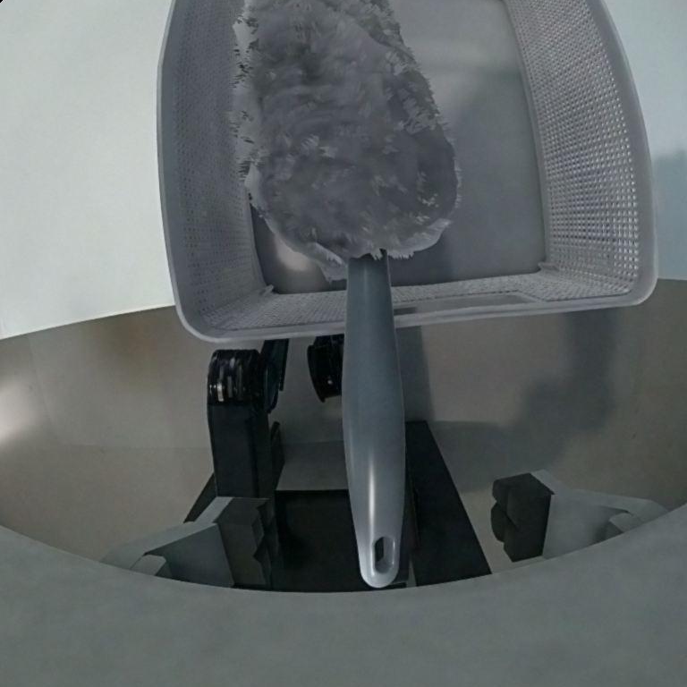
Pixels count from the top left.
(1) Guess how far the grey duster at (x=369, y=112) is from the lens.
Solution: Its depth is about 11.1 cm.
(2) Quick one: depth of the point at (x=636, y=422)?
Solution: Close to 111.7 cm.
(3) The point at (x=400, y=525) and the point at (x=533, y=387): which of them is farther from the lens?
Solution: The point at (x=533, y=387) is further away.
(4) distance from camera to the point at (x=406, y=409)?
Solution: 111.5 cm from the camera.
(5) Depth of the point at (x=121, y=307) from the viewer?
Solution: Somewhere near 29.0 cm.
